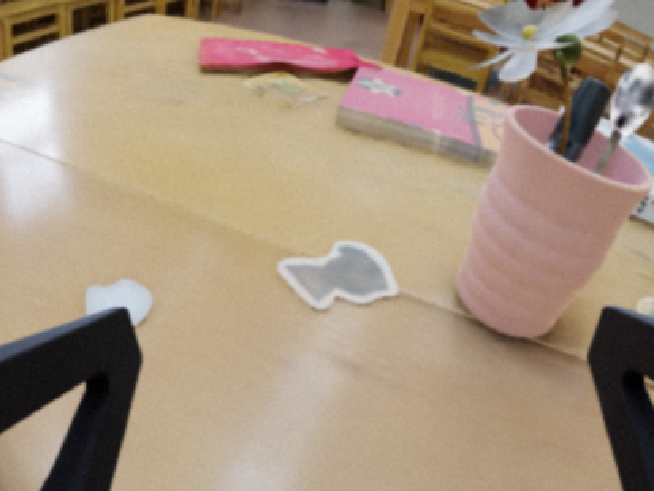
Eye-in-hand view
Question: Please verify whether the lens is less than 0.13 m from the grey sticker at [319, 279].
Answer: no

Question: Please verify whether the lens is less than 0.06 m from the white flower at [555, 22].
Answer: no

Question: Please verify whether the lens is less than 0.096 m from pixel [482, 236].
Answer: no

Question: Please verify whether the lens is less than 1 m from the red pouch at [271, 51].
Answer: yes

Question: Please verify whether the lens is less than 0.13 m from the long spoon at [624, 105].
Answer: no

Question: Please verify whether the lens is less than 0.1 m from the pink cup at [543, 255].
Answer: no

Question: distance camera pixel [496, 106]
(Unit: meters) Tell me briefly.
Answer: The image puts pixel [496, 106] at a depth of 0.489 m.

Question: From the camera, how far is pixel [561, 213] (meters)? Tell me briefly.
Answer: The range from the camera to pixel [561, 213] is 0.177 m.

